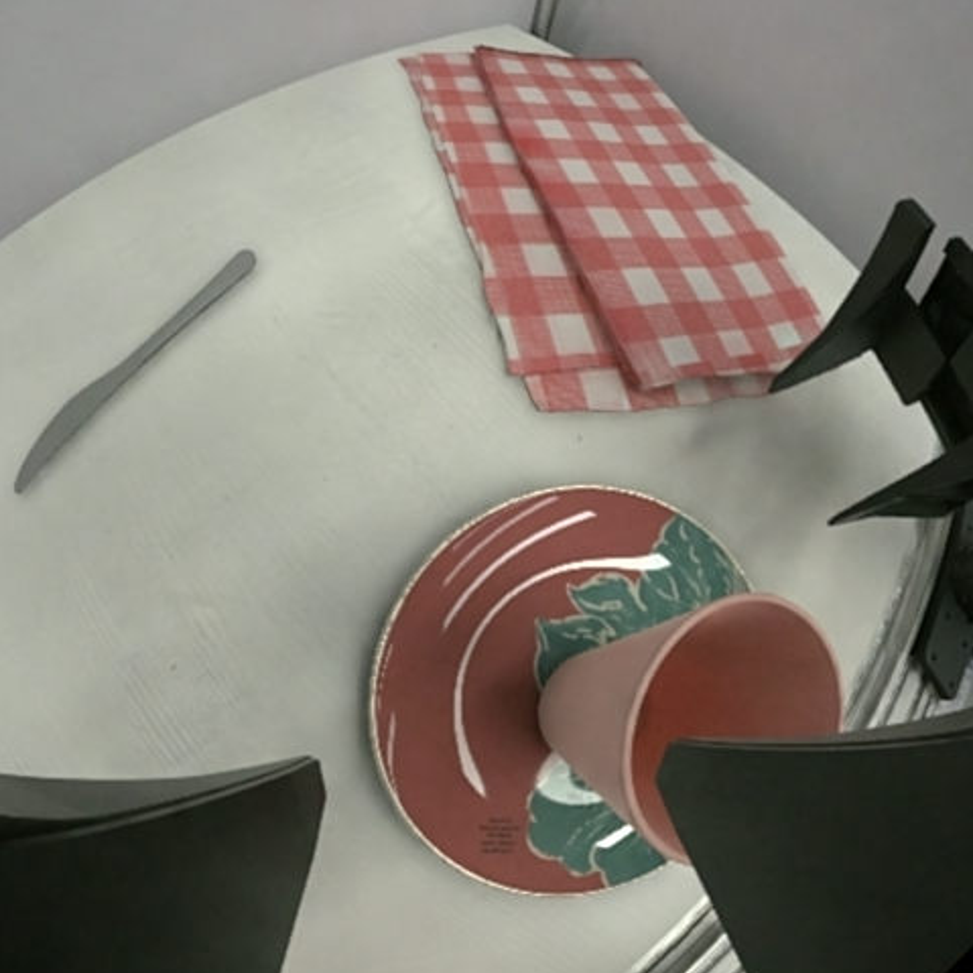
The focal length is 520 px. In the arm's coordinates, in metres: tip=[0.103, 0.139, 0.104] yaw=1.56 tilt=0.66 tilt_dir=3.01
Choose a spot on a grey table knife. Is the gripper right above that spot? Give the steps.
Grey table knife: at (224, 277)
Where the gripper would land: (427, 699)
Error right in the image ≈ -0.139 m
Error up in the image ≈ 0.248 m
Image right, in the arm's axes = (cos(yaw), sin(yaw)) = (cos(1.56), sin(1.56)) = (0.011, 1.000)
Image up, in the arm's axes = (-sin(yaw), cos(yaw)) = (-1.000, 0.011)
Move = error right * image right + error up * image up = -0.139 * (0.011, 1.000) + 0.248 * (-1.000, 0.011) = (-0.250, -0.136) m
Target = tip + move = (0.103, 0.139) + (-0.250, -0.136) = (-0.147, 0.003) m
Length of the move = sqrt((-0.250)^2 + (-0.136)^2) = 0.285 m
Lined up (within 0.02 m)? 0.285 >= 0.02, so no
